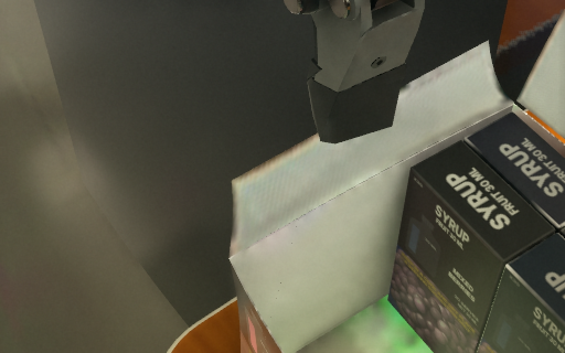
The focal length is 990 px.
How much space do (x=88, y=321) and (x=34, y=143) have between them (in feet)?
1.10

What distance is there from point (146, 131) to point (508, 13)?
0.57 metres

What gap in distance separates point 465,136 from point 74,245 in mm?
1088

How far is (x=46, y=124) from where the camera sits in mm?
1549

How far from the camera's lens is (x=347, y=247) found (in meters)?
0.39

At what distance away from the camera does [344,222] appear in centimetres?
37.4

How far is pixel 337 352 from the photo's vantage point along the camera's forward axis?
0.43m

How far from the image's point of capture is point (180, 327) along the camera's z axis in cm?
132.1

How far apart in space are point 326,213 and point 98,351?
3.260 feet

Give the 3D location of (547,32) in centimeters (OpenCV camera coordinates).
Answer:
(14.1, -7.7, 52.9)

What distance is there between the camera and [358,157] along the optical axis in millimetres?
365

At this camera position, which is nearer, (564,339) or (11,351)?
(564,339)

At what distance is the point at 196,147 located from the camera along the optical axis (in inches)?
35.35

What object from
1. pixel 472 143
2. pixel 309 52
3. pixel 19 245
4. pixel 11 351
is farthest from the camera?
pixel 19 245

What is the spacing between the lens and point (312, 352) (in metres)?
0.43

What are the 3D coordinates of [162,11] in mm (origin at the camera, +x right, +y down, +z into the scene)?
(-96, -133, 800)

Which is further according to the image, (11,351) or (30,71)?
(30,71)
